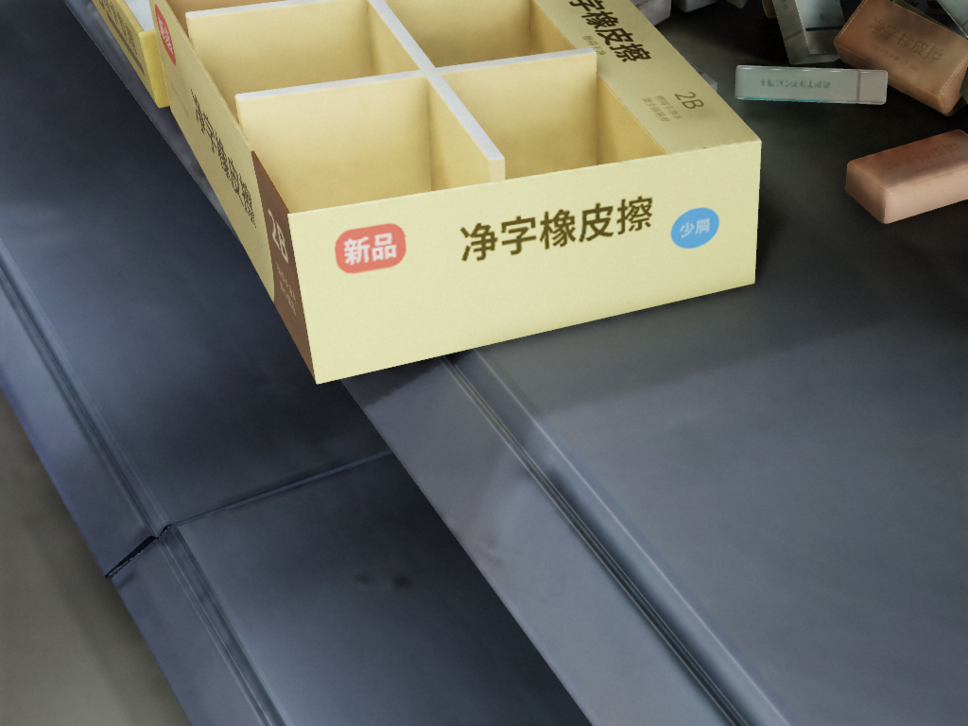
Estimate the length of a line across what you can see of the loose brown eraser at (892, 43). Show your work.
Real span ~ 5.0 cm
Endpoints: (848, 20), (962, 80)
Span in pixels = sqrt((962 - 848)**2 + (80 - 20)**2) = 129 px
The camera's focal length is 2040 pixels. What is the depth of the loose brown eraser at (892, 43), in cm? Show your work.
Distance = focal length * real span / span in pixels = 2040 * 5.0 / 129 = 79.1 cm
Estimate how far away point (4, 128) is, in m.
1.428
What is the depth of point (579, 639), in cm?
58.4
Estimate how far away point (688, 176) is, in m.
0.649
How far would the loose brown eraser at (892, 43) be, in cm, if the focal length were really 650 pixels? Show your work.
Distance = focal length * real span / span in pixels = 650 * 5.0 / 129 = 25.2 cm
